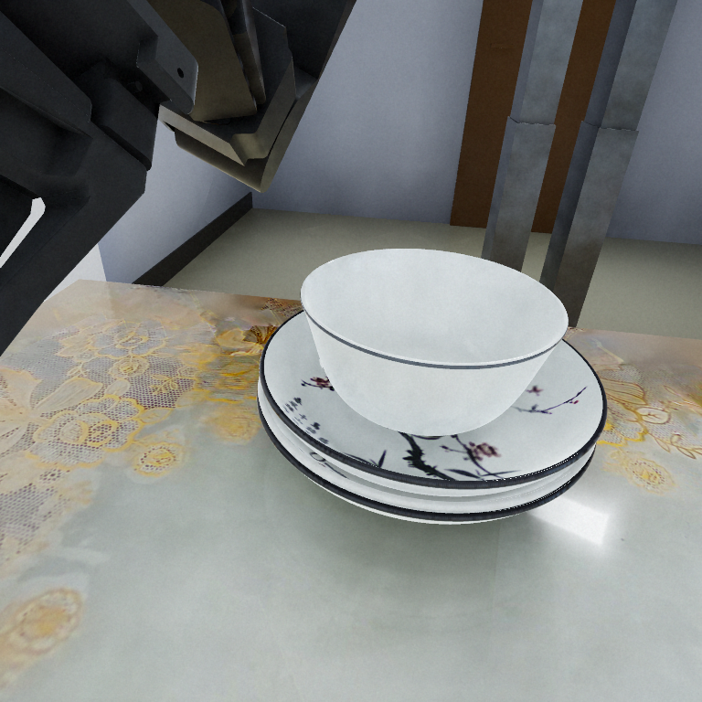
**What depth does the camera see the point at (292, 324) at, in cm?**
29.9 cm

**Depth reading at the white plate near (352, 496), in cm?**
20.5 cm

**Is the separation between the white bowl near (477, 356) and the camera under 60 cm? (yes/no)**
yes

